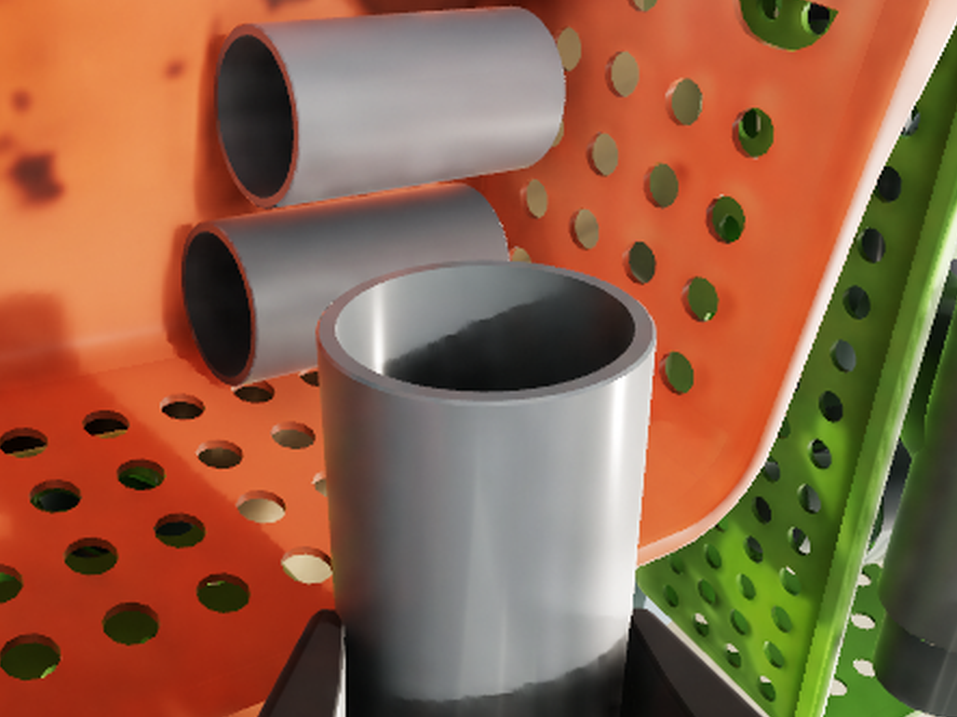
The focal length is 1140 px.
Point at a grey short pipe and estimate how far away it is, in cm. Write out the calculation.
Pixel: (437, 540)
Edges: (333, 570), (635, 570)
Size in pixels = 635 − 333 = 302 px
Physical size ≈ 2.8 cm
Distance = focal length × physical size ÷ size in pixels = 1140 × 2.8 ÷ 302 = 10.6 cm
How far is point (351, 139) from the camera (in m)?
0.187
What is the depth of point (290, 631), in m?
0.164
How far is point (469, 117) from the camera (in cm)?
19.9
